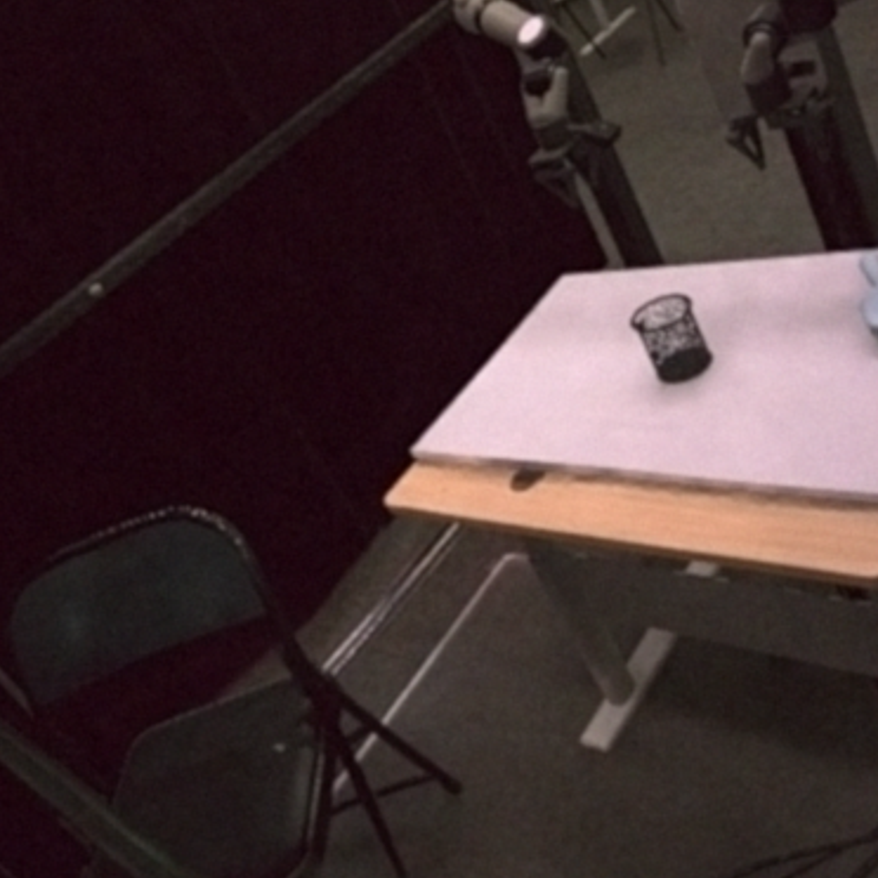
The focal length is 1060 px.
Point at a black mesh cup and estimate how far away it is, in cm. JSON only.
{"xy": [676, 364], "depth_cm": 154.2}
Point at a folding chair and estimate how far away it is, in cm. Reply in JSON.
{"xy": [185, 569], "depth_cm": 164.5}
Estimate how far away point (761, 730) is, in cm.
172.6
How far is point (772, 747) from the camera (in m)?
1.690
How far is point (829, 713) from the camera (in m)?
1.692
